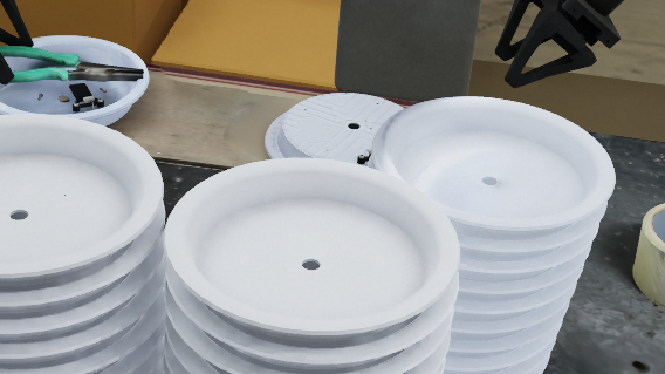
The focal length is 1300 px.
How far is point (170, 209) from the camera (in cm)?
121.7
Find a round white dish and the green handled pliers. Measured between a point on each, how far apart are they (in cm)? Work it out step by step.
Round white dish: at (522, 141), depth: about 102.2 cm
Green handled pliers: at (125, 73), depth: about 134.7 cm
Gap in the image plane: about 38.0 cm
Depth gap = 134.7 - 102.2 = 32.5 cm
Straight-line distance = sqrt(gap in the image plane^2 + depth gap^2) = sqrt(38.0^2 + 32.5^2) = 50.0 cm
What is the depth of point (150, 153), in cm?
128.6
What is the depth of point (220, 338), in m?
0.736
